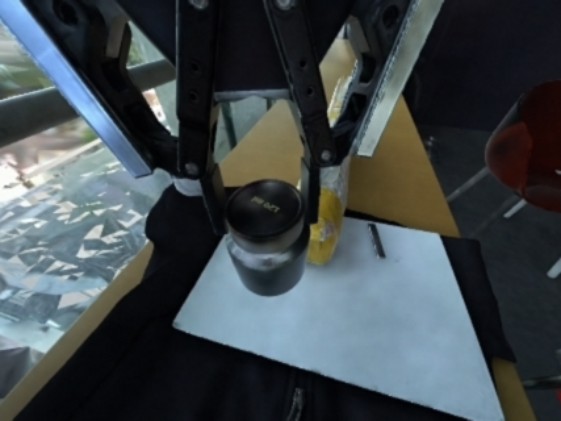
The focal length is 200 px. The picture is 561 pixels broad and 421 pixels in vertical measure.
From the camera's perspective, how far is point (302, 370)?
188mm

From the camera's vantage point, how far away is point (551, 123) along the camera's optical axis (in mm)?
937

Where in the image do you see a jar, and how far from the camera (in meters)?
(256,270), 0.122 meters

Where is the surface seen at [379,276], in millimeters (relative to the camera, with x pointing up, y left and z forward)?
(-80, -121, 237)

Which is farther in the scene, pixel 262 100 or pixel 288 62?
pixel 262 100

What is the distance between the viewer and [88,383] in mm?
163

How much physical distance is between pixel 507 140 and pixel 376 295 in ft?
3.782

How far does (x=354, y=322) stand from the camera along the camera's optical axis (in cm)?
20.4

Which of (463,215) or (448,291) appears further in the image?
(463,215)

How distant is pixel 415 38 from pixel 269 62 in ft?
0.176

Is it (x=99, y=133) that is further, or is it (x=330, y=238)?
(x=330, y=238)

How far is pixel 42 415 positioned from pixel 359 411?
0.231 m

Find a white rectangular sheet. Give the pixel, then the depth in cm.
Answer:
(358, 329), 19.9 cm

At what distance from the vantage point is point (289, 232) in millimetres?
110

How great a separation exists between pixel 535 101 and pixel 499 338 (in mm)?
1388

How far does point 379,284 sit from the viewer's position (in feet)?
0.756

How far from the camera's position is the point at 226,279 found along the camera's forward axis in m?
0.244

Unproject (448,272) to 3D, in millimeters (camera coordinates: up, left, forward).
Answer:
(-77, -209, 237)

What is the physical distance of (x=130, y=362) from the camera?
0.182 m
